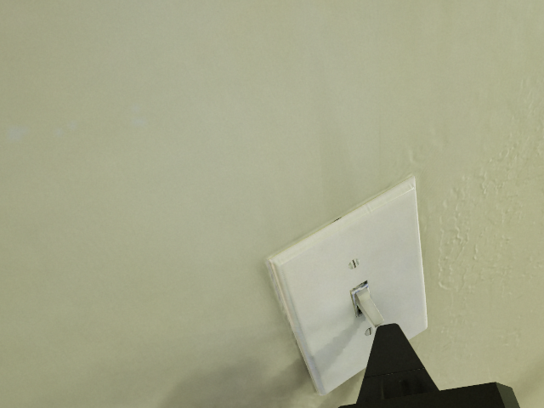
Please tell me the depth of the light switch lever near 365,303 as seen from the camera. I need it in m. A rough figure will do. About 0.29 meters.
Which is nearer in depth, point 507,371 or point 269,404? Point 269,404.
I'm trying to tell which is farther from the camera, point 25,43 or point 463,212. Point 463,212.
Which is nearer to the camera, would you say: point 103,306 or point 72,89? Point 72,89.
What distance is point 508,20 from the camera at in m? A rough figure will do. About 0.23 meters.
